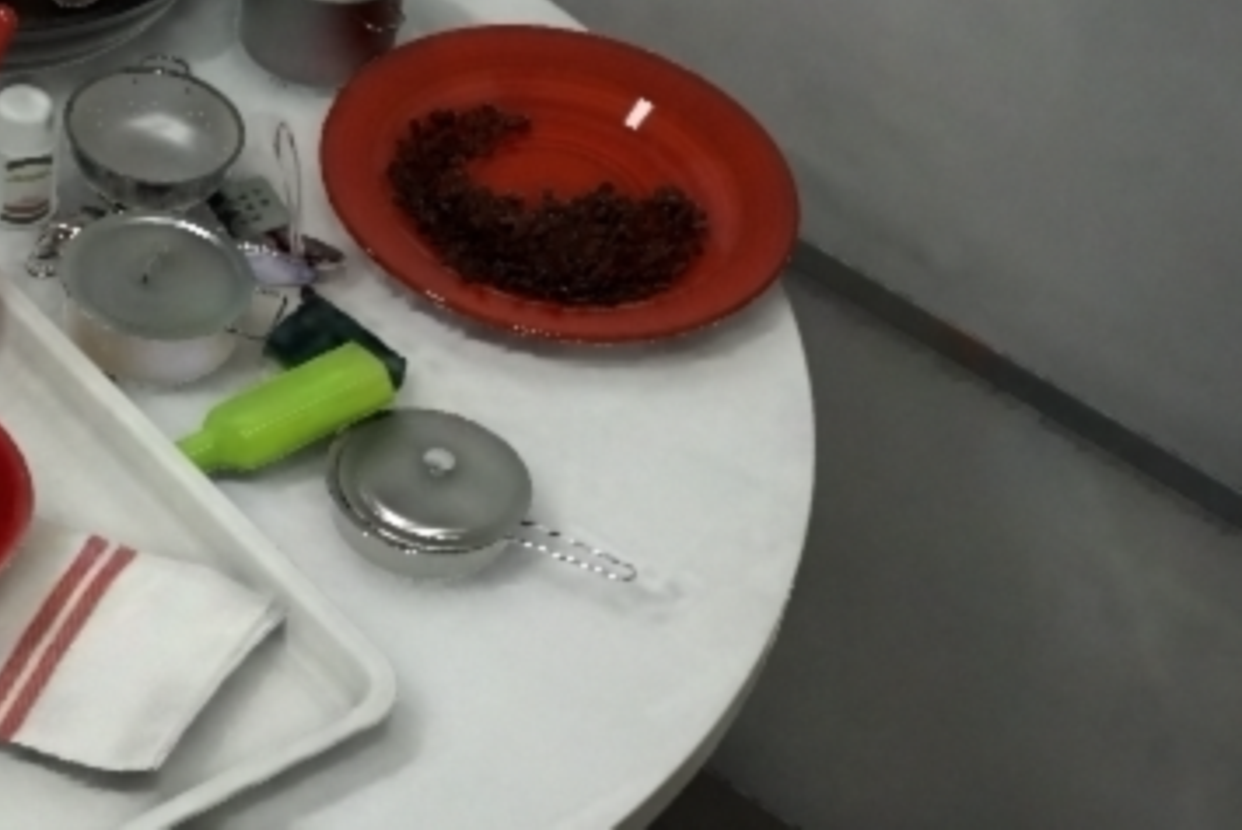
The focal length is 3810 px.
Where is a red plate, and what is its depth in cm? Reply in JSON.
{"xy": [575, 103], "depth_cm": 211.8}
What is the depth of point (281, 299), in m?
1.974
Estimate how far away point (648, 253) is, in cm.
202.4
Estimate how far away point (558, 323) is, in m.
1.956
